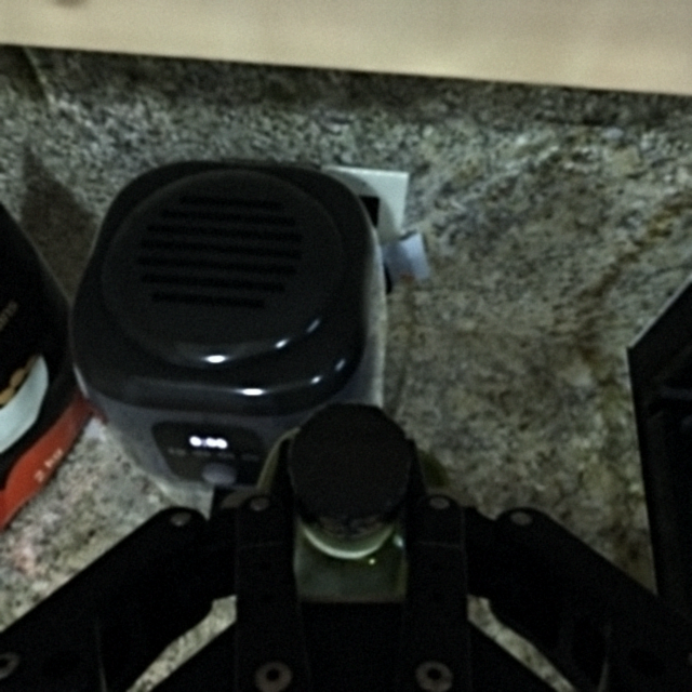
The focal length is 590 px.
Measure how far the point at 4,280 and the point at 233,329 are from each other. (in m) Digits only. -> 0.246
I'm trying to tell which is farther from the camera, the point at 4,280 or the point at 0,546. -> point at 0,546
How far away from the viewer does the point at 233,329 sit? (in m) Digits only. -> 0.377
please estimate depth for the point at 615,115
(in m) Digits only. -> 0.444
